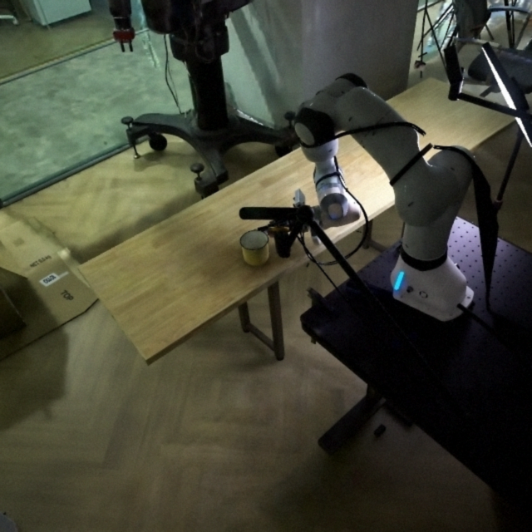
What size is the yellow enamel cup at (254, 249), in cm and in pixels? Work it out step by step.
True size ≈ 12.4 cm
Edges: (254, 228), (254, 265)
Apparent size = 265 − 228 = 37 px
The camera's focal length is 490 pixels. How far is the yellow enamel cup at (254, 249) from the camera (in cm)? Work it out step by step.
Depth = focal length × true size / apparent size = 490 × 12.4 / 37 = 164.2 cm
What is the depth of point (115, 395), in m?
2.170
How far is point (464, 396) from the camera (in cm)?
117.9
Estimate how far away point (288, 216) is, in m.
1.161
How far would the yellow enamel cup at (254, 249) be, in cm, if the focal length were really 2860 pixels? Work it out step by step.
Depth = focal length × true size / apparent size = 2860 × 12.4 / 37 = 958.5 cm
